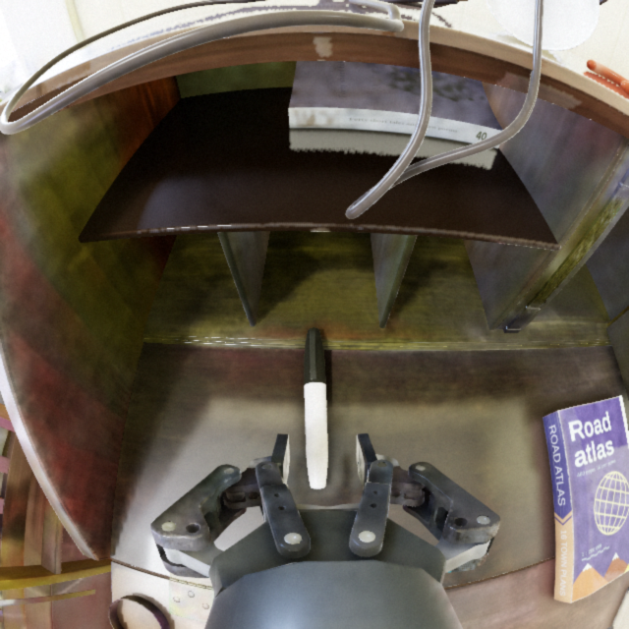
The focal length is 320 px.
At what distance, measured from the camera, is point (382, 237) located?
28.3 cm

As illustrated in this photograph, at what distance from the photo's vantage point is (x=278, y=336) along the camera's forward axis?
294 millimetres

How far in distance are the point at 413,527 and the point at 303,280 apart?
0.833 ft

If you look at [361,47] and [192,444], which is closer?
[361,47]

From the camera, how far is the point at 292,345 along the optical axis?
29.2cm

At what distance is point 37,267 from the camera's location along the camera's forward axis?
0.151m

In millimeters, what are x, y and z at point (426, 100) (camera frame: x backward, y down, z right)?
(-89, -74, 39)

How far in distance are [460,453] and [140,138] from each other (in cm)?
42.3

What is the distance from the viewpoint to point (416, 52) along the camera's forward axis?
91 mm

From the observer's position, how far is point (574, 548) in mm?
157

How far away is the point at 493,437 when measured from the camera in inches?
9.57

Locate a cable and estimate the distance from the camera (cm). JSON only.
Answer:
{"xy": [30, 119], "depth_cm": 5.3}

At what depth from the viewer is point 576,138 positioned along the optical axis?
14.2 cm

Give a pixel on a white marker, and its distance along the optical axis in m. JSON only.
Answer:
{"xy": [314, 419], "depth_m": 0.241}

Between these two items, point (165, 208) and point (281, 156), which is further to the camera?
point (281, 156)

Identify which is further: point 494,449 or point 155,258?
point 155,258

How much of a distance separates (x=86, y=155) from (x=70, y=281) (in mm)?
99

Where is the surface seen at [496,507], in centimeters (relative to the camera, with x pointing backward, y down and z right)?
(-21.0, 16.7, 15.8)

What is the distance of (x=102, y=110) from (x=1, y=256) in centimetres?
15.2
